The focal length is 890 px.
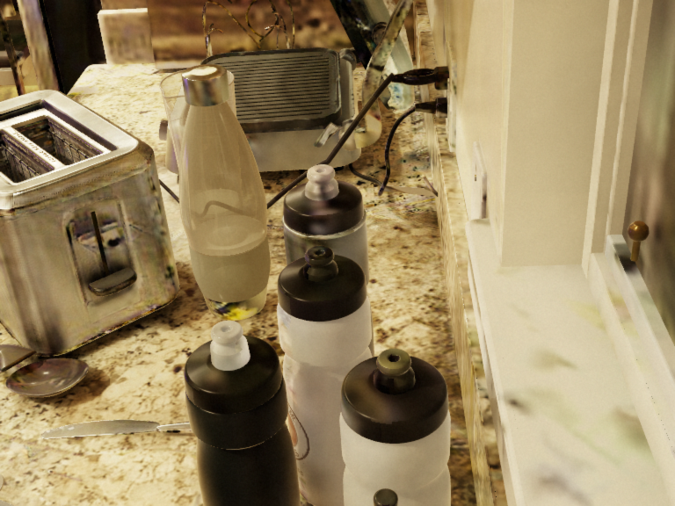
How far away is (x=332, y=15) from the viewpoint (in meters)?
1.614

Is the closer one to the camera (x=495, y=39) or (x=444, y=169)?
(x=495, y=39)

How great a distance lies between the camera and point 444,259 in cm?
104.4

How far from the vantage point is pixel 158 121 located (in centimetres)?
146.8

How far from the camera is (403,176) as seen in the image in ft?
4.120

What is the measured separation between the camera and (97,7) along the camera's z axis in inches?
66.55

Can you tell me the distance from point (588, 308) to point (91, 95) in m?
1.167

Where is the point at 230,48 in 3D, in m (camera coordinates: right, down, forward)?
(-0.197, -0.377, 1.645)

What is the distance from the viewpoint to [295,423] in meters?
0.711

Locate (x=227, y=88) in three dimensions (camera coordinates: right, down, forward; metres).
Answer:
(-0.107, -0.160, 0.869)

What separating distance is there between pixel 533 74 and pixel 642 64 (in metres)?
0.072

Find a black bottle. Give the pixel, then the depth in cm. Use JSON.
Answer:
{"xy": [253, 446], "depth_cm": 61.7}

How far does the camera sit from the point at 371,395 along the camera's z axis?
54.7 cm

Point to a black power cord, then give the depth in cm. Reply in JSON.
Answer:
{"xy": [424, 75], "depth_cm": 105.4}

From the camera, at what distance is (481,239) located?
0.736m

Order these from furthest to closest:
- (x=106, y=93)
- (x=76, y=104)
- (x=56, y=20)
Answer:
(x=56, y=20)
(x=106, y=93)
(x=76, y=104)

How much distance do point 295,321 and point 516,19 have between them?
261 millimetres

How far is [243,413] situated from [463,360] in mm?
292

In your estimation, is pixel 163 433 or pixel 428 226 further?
pixel 428 226
